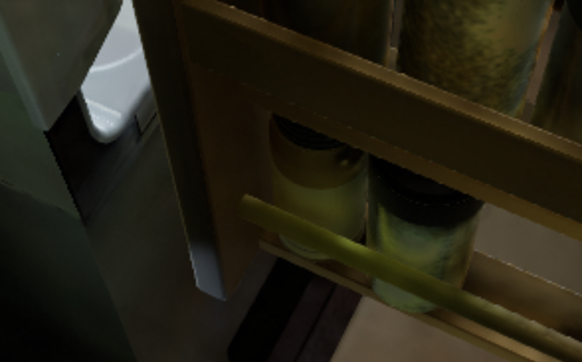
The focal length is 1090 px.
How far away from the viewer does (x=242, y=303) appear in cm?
132.9

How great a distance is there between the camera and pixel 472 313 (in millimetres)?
430

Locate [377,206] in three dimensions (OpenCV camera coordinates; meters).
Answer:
(0.033, 0.010, 0.424)

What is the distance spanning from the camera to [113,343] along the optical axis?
1.03m

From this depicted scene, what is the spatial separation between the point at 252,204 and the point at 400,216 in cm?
7.3

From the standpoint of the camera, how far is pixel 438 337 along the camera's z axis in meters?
0.69

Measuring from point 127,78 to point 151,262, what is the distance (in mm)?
227

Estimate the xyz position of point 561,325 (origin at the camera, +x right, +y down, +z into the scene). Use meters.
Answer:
(0.119, 0.063, 0.482)

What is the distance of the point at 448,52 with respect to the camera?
0.33 meters

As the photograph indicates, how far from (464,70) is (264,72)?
0.06 metres

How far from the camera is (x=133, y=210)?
874 millimetres

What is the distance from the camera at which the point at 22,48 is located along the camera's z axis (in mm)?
600

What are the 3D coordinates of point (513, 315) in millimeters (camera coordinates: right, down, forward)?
(87, 53, 428)

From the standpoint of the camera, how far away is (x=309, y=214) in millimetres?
455

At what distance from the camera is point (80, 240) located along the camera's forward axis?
820mm
